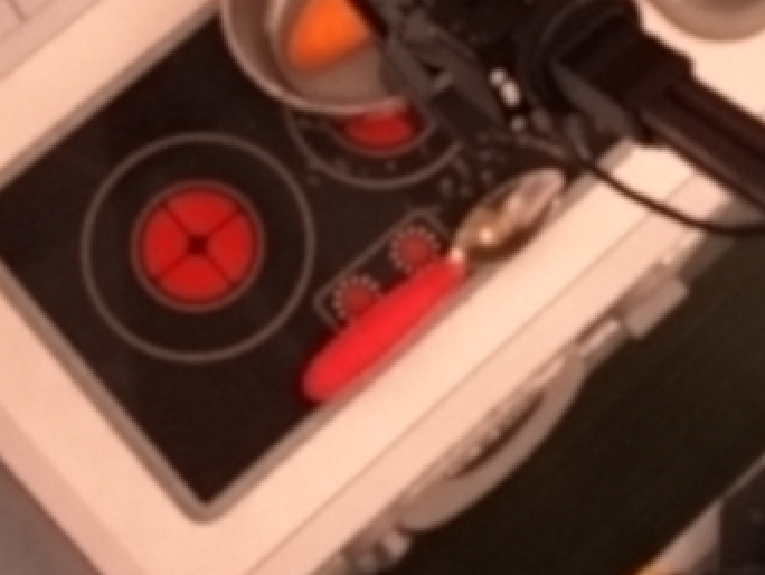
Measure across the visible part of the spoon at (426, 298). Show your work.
Actual size ≈ 15.7 cm
Edge pixels: (319, 398), (560, 174)
Size in the image = √((560 - 319)² + (398 - 174)²) = 329 px
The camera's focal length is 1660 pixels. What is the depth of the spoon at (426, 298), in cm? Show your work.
Depth = focal length · actual size / size in the image = 1660 · 15.7 / 329 = 79.2 cm
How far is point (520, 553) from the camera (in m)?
1.265
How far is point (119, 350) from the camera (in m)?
0.788
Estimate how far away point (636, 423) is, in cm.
129.2
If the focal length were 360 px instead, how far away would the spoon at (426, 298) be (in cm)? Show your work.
Depth = focal length · actual size / size in the image = 360 · 15.7 / 329 = 17.2 cm
